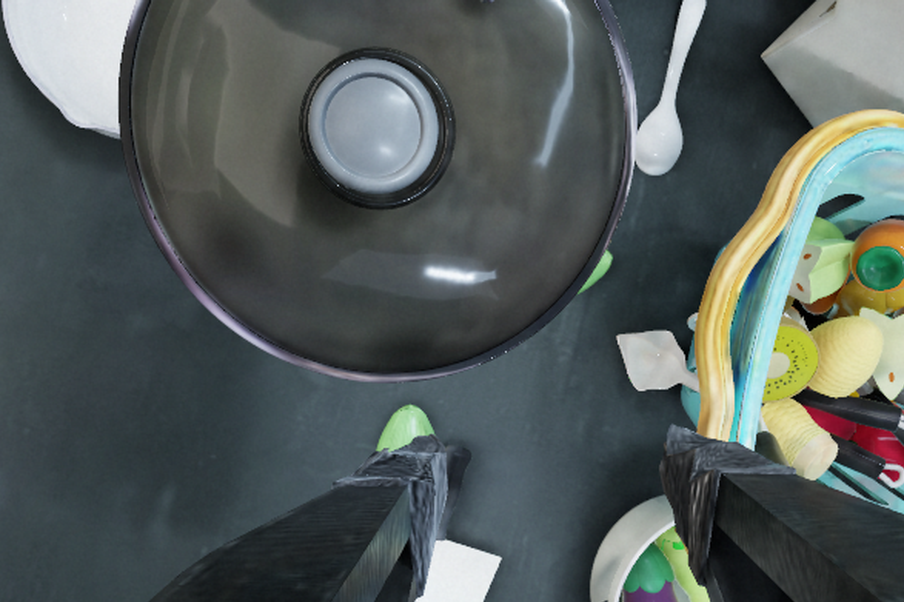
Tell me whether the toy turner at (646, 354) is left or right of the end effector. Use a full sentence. For alignment with the toy turner at (646, 354), the direction of travel is right.
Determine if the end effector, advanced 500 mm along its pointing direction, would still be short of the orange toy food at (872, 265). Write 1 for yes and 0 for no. 0
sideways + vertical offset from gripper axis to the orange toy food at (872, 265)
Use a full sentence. In the tool frame, pointing the fingers straight at the orange toy food at (872, 265) calls for a shift of 175 mm right and 53 mm down.
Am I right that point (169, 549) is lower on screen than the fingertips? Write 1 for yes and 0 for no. 1.
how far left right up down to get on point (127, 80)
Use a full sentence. Relative to where the gripper currently aims, point (127, 80) lies 95 mm left and 61 mm up.
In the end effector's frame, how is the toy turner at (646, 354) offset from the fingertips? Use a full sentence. Using the gripper's own axes, the move from the fingertips to the toy turner at (646, 354) is 77 mm right, 124 mm down and 256 mm forward.
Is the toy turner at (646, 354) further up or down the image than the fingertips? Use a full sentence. In the image, the toy turner at (646, 354) appears further up.
